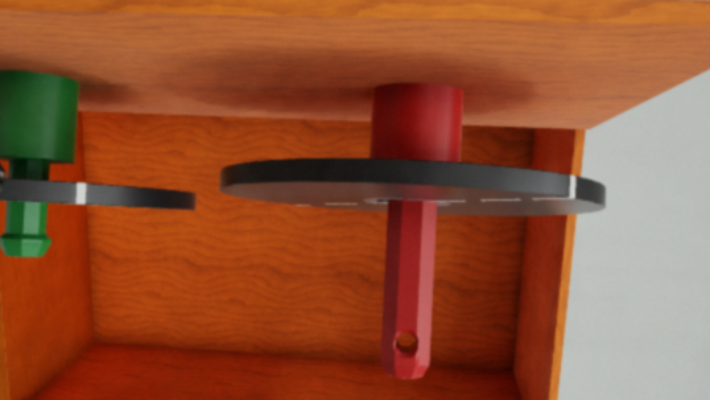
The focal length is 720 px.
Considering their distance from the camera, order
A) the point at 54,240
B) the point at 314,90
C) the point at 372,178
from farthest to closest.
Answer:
the point at 54,240 > the point at 314,90 > the point at 372,178

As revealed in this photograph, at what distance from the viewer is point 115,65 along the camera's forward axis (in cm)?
24.9

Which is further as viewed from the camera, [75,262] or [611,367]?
[611,367]

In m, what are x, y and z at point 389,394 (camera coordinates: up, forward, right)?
(-0.129, 0.479, 0.023)

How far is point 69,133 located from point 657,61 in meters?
0.211

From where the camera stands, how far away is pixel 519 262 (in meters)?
0.501

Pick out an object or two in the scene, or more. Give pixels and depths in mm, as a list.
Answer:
- disc (355, 193): 243 mm

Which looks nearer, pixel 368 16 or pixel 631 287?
pixel 368 16

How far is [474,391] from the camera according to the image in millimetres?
487

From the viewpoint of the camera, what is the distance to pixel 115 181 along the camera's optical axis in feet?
1.677

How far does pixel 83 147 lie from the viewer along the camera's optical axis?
0.507 metres

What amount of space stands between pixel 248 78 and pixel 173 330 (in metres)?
0.321

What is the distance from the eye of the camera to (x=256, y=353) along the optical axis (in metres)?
0.532

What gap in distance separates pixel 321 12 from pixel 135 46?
7.2cm

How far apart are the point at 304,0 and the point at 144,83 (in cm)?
12.7

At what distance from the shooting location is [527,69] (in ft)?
0.744

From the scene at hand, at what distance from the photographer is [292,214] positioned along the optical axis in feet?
1.661

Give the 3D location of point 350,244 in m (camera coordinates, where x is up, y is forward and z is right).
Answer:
(-0.032, 0.508, -0.003)
